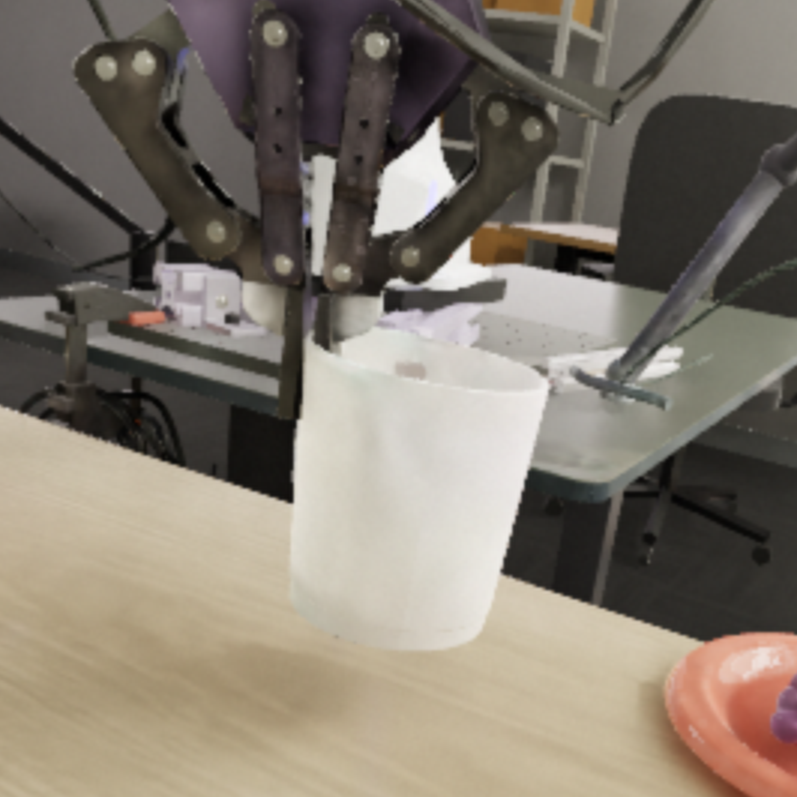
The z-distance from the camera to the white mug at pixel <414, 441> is 11 inches.
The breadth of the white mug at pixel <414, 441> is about 3 inches.
